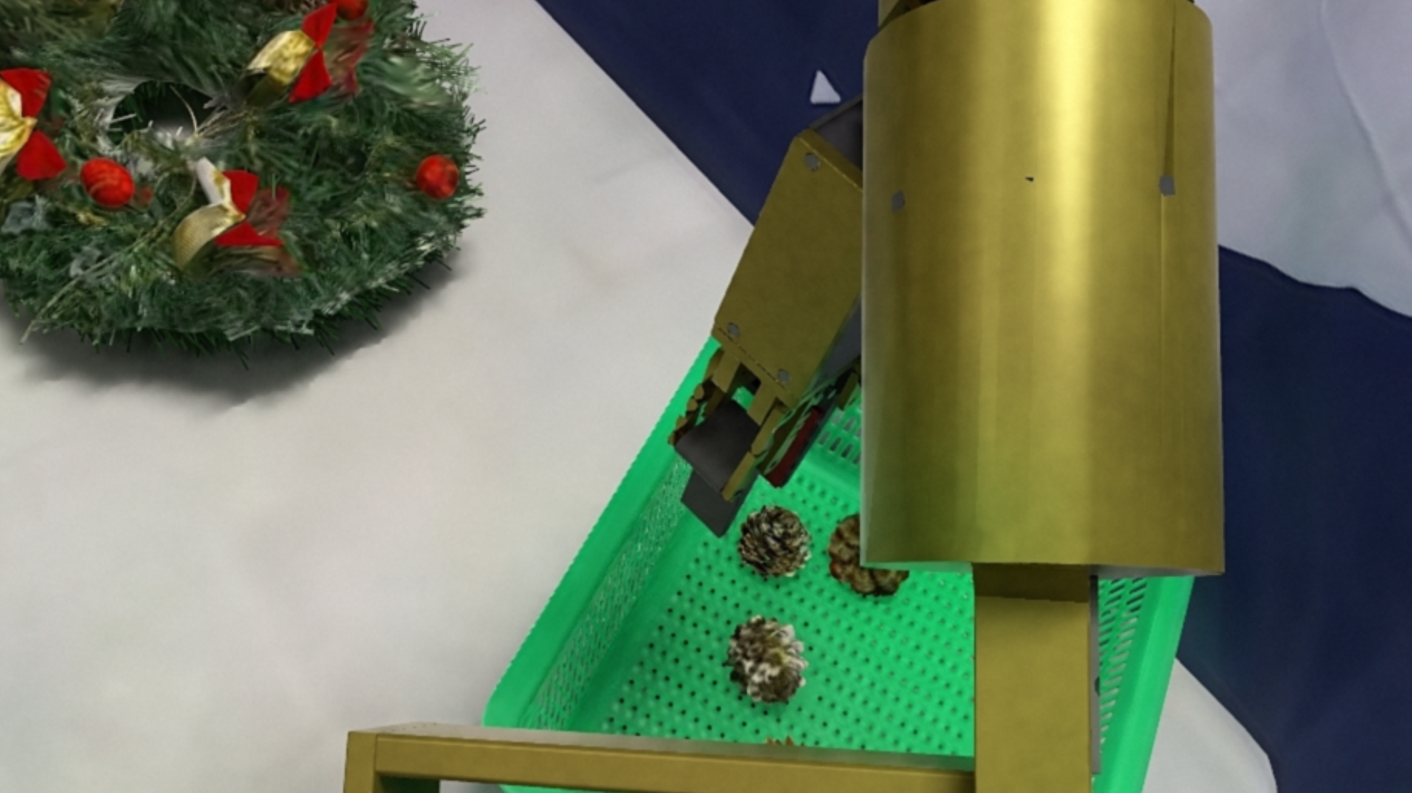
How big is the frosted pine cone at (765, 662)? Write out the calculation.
Actual size ~ 4.3 cm
Opposite edges: (760, 700), (773, 616)
Size in pixels = sqrt((773 - 760)**2 + (700 - 616)**2) = 85 px
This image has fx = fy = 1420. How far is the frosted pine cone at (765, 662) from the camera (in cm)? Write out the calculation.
Distance from the camera = focal length * actual size / size in pixels = 1420 * 4.3 / 85 = 71.8 cm
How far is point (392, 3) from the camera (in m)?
0.832
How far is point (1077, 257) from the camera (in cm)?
24.3
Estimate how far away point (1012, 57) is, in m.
0.250
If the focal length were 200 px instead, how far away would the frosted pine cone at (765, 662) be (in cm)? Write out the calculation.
Distance from the camera = focal length * actual size / size in pixels = 200 * 4.3 / 85 = 10.1 cm
